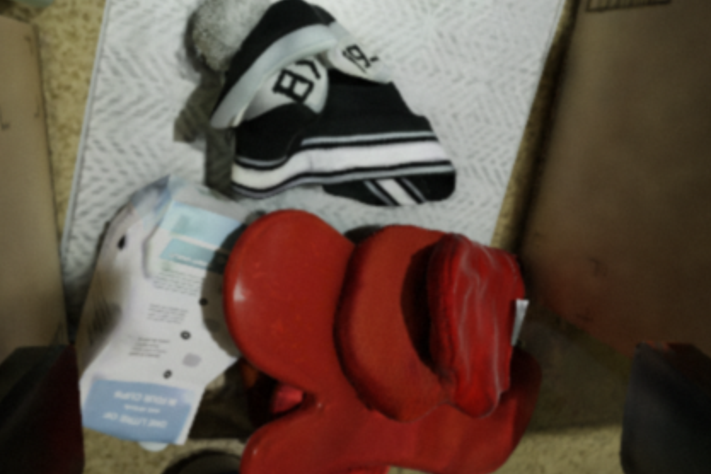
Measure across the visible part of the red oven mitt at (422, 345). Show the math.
Real size ≈ 14.0 cm
Opposite edges: (405, 422), (448, 233)
Apparent size = √((448 - 405)² + (422 - 233)²) = 194 px
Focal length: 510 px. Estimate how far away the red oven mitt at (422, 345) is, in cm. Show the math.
Distance from the camera = focal length · real size / apparent size = 510 · 14.0 / 194 = 36.8 cm
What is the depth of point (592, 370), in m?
0.56
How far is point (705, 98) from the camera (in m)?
0.34
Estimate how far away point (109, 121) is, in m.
0.37
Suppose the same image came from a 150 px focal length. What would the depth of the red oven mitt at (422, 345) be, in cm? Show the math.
Distance from the camera = focal length · real size / apparent size = 150 · 14.0 / 194 = 10.8 cm
